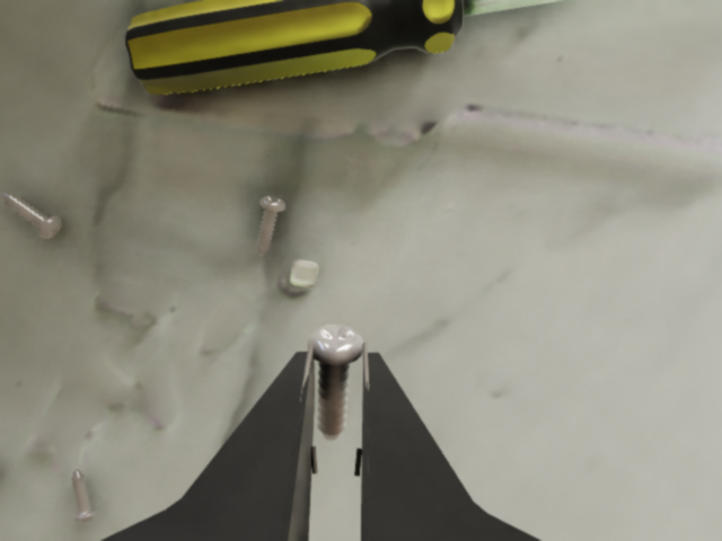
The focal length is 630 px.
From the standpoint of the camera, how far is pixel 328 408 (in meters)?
0.07

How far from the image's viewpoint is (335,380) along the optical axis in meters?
0.07

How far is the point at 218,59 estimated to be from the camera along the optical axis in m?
0.13

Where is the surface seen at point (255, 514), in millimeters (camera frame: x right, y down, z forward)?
(-6, 15, 38)

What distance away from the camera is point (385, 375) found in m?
0.06

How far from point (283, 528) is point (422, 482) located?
0.40 inches

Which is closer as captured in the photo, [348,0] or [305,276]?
[348,0]

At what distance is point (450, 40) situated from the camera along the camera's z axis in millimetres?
130

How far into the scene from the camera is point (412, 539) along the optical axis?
3.6cm

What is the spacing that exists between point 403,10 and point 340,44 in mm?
14

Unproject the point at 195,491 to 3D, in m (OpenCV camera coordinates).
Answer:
(-0.011, 0.014, 0.040)

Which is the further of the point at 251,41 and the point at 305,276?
the point at 305,276

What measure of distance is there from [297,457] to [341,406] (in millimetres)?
26

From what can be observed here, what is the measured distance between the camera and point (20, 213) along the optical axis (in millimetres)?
149

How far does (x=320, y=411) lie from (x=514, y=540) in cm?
3.7

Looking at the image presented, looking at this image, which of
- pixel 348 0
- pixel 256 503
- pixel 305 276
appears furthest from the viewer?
pixel 305 276

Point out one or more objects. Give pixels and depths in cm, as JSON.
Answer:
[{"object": "small silver screw", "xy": [343, 344], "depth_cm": 6.6}]

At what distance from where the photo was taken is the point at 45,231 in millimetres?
147
